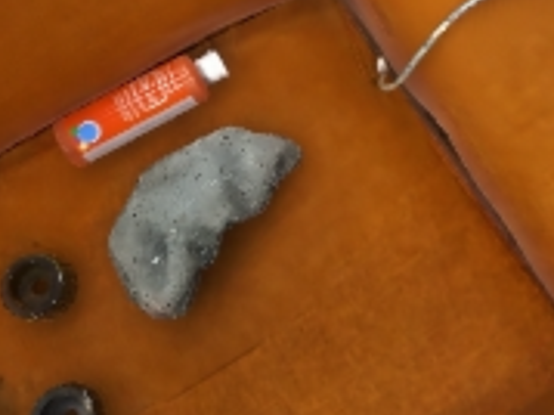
What depth would a depth sensor at the camera report for the dark ridged cylinder near x=17, y=301?
A) 74.2 inches
B) 36.6 inches
B
Along the viewing direction, how far away is the spot at x=212, y=249?
A) 55.5 inches
B) 88.1 inches
C) 34.9 inches
C
i need the depth for the orange bottle near x=100, y=119
A) 36.3 inches
B) 19.5 inches
A
Tell me the distance between the camera and the spot at x=82, y=252.
A) 66.7 inches
B) 37.6 inches
B
Would you say the spot at x=314, y=261 sits under 20 inches away from the camera?
A) No
B) Yes
A
Let me know whether the spot at x=264, y=246 is farther from the camera than 20 inches.
A) No
B) Yes
B
